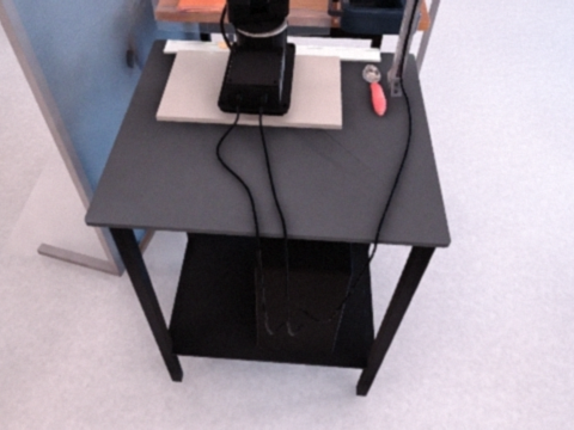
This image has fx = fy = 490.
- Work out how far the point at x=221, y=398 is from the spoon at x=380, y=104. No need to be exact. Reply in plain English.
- roughly 0.8 meters
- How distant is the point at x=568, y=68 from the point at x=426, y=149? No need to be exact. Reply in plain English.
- Approximately 1.7 meters.
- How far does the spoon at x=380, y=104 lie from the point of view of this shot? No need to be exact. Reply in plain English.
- I'd say 0.9 meters.
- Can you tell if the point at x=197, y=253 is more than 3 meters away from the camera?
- no
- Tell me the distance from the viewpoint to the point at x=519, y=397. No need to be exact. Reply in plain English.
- 1.2 meters or so.
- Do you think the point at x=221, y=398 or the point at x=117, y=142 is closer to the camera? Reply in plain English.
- The point at x=117, y=142 is in front.
